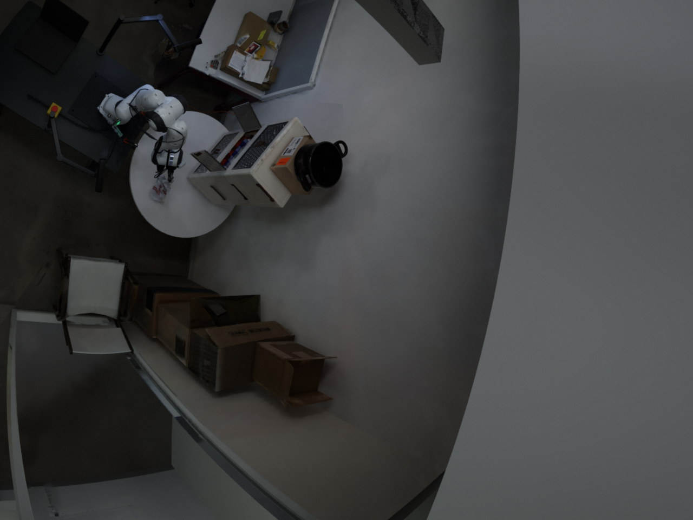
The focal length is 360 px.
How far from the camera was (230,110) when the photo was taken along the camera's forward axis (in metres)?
3.054

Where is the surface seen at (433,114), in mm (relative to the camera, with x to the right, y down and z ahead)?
(455, -764, 1723)

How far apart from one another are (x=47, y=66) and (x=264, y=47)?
5.493ft

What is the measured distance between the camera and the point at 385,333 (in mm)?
1757

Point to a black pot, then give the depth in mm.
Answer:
(318,157), 1937 mm

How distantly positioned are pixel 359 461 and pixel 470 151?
1531 millimetres

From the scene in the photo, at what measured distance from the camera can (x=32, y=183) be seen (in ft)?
6.337

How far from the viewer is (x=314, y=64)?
90.34 inches

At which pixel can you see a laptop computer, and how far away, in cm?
(45, 38), 125.4 cm

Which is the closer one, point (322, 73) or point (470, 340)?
point (470, 340)

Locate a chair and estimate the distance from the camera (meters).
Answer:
(104, 279), 2.096 meters

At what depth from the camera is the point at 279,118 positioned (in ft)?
8.336

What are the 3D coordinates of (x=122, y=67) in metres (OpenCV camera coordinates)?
(-1.416, -1.214, 1.708)

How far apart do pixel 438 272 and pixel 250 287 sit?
1422 millimetres

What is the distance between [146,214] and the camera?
83.44 inches

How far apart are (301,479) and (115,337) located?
64.81 inches

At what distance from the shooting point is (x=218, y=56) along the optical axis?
7.317 ft

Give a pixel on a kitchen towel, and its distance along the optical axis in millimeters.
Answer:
(159, 190), 2055 millimeters

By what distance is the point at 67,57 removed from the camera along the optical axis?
4.657 feet

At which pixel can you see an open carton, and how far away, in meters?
(211, 359), 1.743 meters

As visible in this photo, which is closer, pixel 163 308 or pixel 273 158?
pixel 273 158

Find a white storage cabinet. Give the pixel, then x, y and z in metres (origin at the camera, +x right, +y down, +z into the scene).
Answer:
(209, 166), at (-0.849, -0.583, 2.051)

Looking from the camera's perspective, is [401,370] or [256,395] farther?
[256,395]
